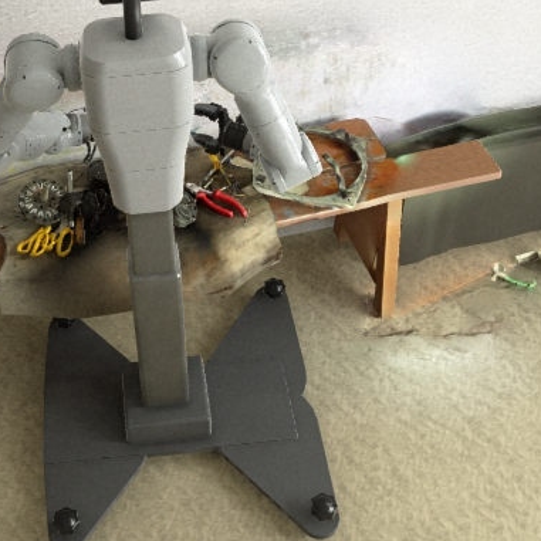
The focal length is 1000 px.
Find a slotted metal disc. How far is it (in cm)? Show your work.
Pixel: (50, 206)
Edges: (18, 201), (58, 201)
Apparent span = 58 - 18 = 40 px
True span ≈ 10.3 cm
Distance = focal length * true span / apparent span = 1000 * 10.3 / 40 = 257.5 cm
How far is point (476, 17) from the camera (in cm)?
279.6
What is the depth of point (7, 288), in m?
2.477
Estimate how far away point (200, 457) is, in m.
2.614
